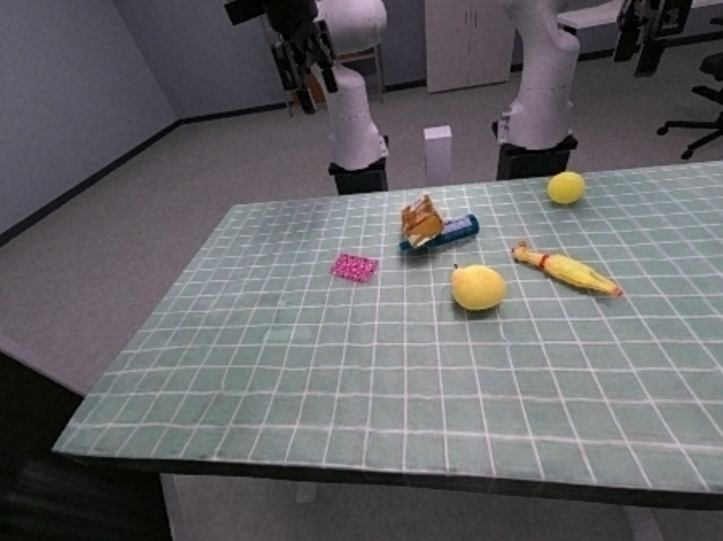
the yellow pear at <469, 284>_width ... 0.07 m
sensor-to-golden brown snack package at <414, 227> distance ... 0.53 m
